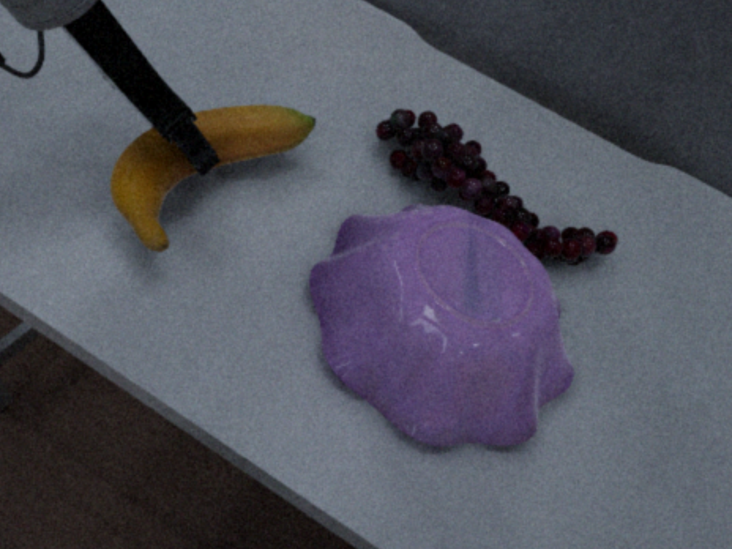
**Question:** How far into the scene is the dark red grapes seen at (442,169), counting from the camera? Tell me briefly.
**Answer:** 451 mm, roughly.

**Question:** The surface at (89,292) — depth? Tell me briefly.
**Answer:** It's about 345 mm away.

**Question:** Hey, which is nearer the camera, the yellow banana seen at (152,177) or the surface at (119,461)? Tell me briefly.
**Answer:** Pretty sure it's the yellow banana seen at (152,177).

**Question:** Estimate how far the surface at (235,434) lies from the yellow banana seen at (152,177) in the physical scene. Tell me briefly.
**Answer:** ~185 mm

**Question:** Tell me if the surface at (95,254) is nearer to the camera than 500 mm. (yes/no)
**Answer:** Yes

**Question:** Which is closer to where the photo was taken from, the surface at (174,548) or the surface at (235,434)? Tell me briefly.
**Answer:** The surface at (235,434), by the look of it.

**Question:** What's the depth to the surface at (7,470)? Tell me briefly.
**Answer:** 894 mm, roughly.

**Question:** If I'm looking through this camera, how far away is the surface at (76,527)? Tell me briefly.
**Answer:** Around 877 mm.

